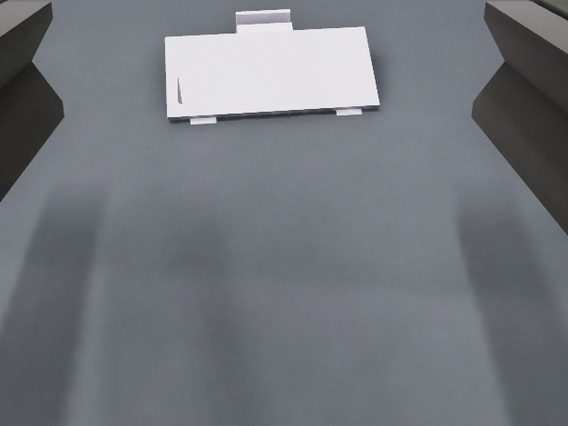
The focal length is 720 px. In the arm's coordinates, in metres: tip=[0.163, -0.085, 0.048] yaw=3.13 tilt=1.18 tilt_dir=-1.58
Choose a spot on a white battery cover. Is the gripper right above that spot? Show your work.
White battery cover: pixel (259, 56)
Spot straight below the gripper: (266, 174)
Offset right in the picture ~ -0.001 m
Offset up in the picture ~ 0.033 m
Picture right, in the arm's axes = (cos(yaw), sin(yaw)) = (cos(3.13), sin(3.13)) = (-1.000, 0.012)
Picture up, in the arm's axes = (-sin(yaw), cos(yaw)) = (-0.012, -1.000)
Move = offset right * picture right + offset up * picture up = -0.001 * (-1.000, 0.012) + 0.033 * (-0.012, -1.000) = (0.001, -0.033) m
Goal = tip + move = (0.163, -0.085) + (0.001, -0.033) = (0.164, -0.118) m
Distance to move = sqrt(0.001**2 + (-0.033)**2) = 0.033 m
Lined up (within 0.02 m)? 0.033 >= 0.02, so no
